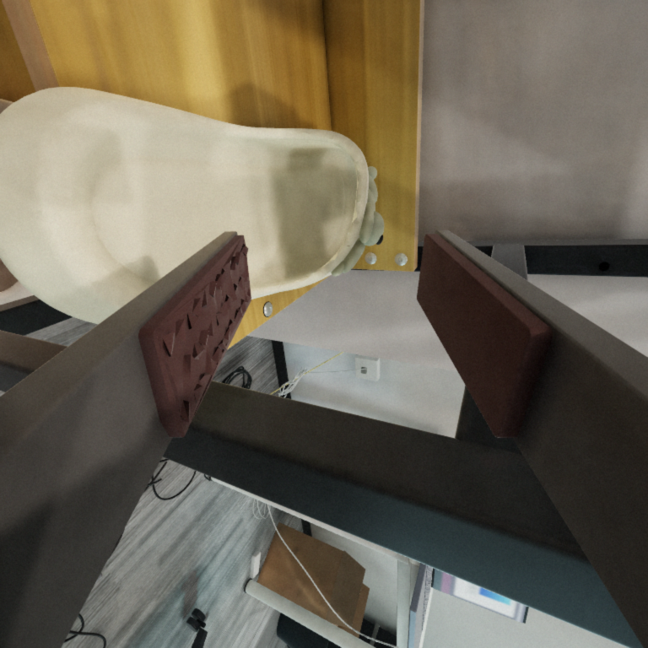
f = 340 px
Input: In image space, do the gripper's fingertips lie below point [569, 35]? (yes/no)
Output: Yes
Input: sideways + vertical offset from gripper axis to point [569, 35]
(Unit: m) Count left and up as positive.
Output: -0.180, +0.103
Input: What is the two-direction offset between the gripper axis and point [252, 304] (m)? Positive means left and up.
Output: +0.054, -0.066
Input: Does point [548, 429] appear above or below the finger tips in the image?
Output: Below
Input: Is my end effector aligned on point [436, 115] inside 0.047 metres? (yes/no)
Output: No
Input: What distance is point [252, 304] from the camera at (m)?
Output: 0.232
